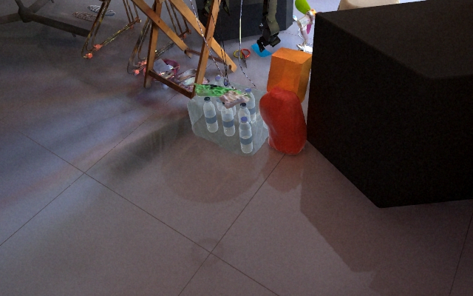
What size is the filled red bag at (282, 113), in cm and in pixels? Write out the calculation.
Actual span ≈ 44.8 cm
Endpoints: (280, 151), (287, 48)
Apparent span = √((287 - 280)² + (151 - 48)²) = 103 px
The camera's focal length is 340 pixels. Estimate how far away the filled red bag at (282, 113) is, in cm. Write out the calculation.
Depth = focal length · actual span / apparent span = 340 · 44.8 / 103 = 147.9 cm
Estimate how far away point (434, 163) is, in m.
1.15
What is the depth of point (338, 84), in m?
1.22
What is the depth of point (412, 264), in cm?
118.6
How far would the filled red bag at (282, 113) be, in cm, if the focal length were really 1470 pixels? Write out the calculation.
Depth = focal length · actual span / apparent span = 1470 · 44.8 / 103 = 639.4 cm
